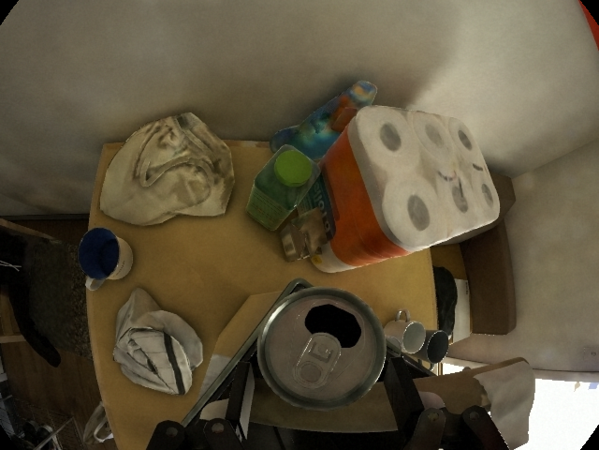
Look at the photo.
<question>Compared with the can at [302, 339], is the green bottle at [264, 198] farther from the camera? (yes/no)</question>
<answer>Yes</answer>
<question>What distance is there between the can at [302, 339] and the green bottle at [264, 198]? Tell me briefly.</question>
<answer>Estimated: 327 millimeters.</answer>
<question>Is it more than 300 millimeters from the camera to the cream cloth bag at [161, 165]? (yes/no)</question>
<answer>Yes</answer>
